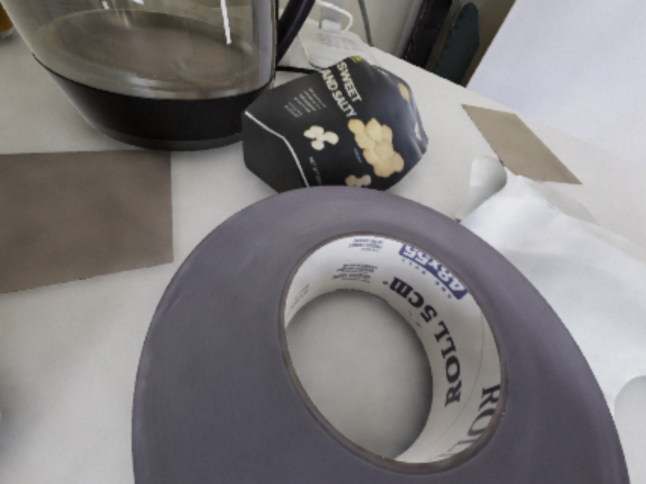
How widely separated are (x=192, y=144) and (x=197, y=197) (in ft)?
0.161

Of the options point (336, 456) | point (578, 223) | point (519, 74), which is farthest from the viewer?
point (519, 74)

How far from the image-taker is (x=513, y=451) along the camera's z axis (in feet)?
0.222

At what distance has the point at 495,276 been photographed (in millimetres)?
110

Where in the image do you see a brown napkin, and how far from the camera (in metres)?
(5, 244), 0.136 metres

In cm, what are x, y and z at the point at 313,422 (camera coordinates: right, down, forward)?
(-0.2, 4.5, 6.6)

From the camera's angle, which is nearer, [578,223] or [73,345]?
[73,345]

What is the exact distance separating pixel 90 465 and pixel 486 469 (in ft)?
0.427

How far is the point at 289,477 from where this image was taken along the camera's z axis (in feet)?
0.192

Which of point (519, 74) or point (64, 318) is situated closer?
point (64, 318)

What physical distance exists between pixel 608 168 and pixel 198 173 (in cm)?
51.4

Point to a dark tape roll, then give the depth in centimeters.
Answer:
[195,374], 6.9 centimeters

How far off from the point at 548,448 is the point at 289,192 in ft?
0.414

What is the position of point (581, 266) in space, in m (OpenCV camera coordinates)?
(0.146, 0.013, 0.135)

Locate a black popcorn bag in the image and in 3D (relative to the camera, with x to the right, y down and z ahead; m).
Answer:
[362, 132], at (0.029, -0.080, 0.176)

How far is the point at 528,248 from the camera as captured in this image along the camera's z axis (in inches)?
6.22

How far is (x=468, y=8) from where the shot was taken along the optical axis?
109.9 cm

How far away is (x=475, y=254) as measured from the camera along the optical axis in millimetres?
117

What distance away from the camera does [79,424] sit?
0.103 m

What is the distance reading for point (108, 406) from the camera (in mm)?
107
